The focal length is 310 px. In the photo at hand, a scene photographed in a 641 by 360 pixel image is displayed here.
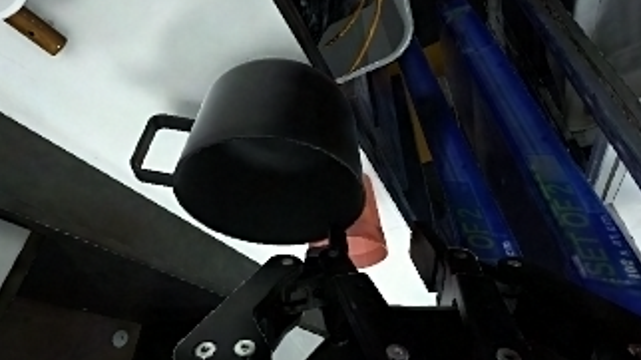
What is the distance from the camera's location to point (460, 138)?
2.392 feet

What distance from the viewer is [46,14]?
8.04 inches

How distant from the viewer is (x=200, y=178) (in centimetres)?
23.4

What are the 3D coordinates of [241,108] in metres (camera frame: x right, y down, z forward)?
(-0.043, -0.036, 0.175)

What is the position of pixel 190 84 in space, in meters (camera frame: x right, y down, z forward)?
(-0.097, -0.067, 0.242)

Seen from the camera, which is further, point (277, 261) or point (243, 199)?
point (243, 199)

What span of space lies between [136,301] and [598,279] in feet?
2.222

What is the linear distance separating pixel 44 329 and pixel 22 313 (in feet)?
0.124

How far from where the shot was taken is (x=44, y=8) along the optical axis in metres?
0.202

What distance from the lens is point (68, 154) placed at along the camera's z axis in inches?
11.75

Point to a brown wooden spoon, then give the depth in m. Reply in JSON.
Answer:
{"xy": [50, 44], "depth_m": 0.206}

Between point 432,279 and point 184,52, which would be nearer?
point 432,279

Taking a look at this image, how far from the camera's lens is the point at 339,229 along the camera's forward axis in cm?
15.1

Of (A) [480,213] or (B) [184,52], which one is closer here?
(B) [184,52]

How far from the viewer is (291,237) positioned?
25.9 centimetres

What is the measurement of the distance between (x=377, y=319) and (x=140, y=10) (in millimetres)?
223

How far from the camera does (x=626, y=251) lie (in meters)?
0.449

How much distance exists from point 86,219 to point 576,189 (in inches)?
27.52
